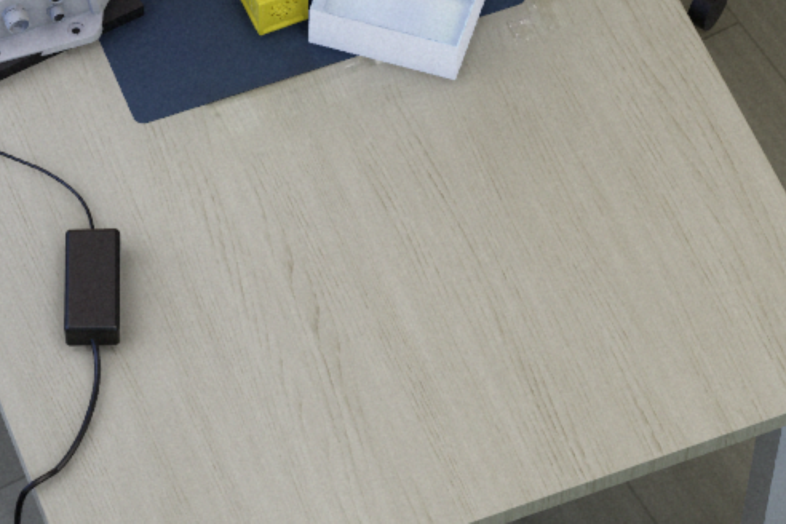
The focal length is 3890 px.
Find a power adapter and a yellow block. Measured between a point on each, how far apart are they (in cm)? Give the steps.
Power adapter: pixel (101, 264), depth ≈ 352.8 cm
Yellow block: pixel (272, 10), depth ≈ 368.8 cm
Difference across the image ≈ 27.9 cm
Depth difference = 368.8 - 352.8 = 16.0 cm
Total distance = √(difference across the image² + depth difference²) = √(27.9² + 16.0²) = 32.2 cm
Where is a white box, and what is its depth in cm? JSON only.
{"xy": [369, 2], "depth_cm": 373.2}
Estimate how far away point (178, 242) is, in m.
3.578
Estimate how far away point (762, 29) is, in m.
4.625
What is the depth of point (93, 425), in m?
3.466
